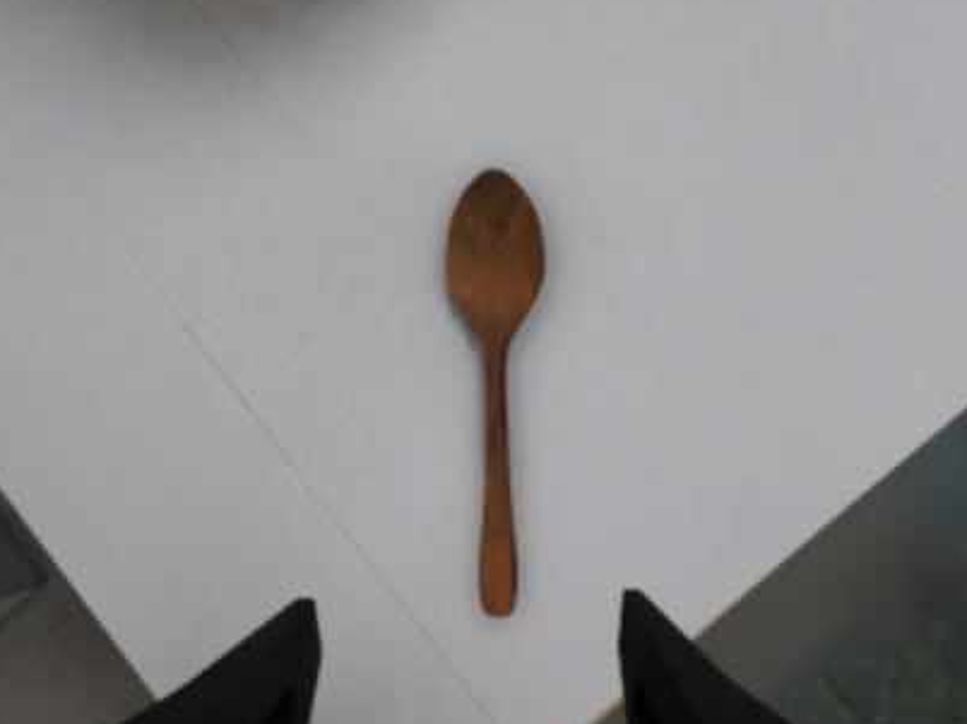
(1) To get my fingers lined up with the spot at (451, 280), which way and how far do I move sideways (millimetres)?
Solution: left: 18 millimetres
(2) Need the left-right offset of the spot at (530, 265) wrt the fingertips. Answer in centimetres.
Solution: right: 1.6 centimetres
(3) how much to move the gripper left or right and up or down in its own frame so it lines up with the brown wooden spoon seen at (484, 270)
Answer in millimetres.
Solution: left: 3 millimetres, then up: 14 millimetres
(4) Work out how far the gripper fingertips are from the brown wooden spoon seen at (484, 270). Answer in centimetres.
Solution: approximately 19.6 centimetres
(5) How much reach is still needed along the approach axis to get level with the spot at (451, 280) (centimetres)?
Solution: approximately 18.9 centimetres
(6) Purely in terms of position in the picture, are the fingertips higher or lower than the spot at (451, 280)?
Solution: lower
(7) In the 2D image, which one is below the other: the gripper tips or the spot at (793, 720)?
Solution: the spot at (793, 720)
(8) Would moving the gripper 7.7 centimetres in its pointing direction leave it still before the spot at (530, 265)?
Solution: yes
